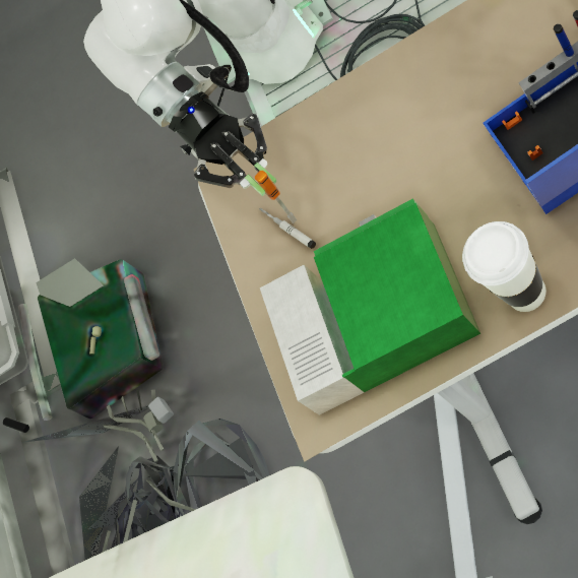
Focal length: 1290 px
### Measure the width of the green box near <341, 323> from the image. (Unit: feet)
about 1.0 ft

### what is distance of the blue kit near <574, 120> to the camera
(Unit: feet)
about 6.5 ft

### Calculate the distance from the big screwdriver near <272, 192> to the blue kit near <574, 120>. (Unit: feet)
about 1.6 ft

### Please report the distance between the lens and the big screwdriver near <272, 192>. (Unit: feet)
about 6.4 ft

